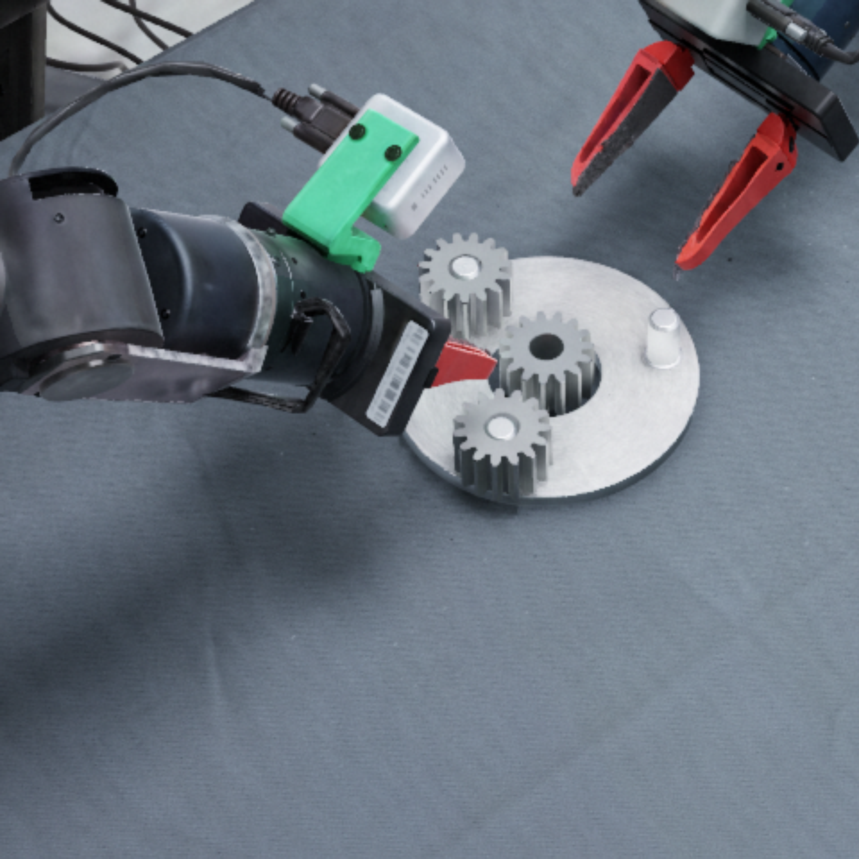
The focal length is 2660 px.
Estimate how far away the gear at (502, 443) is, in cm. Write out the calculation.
Actual size ≈ 4.6 cm
Endpoints: (502, 388), (502, 497)
Size in the image = 497 - 388 = 109 px
Distance = focal length · actual size / size in the image = 2660 · 4.6 / 109 = 112.3 cm
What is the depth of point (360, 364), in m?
1.031
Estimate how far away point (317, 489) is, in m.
1.151
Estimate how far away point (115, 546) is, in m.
1.133
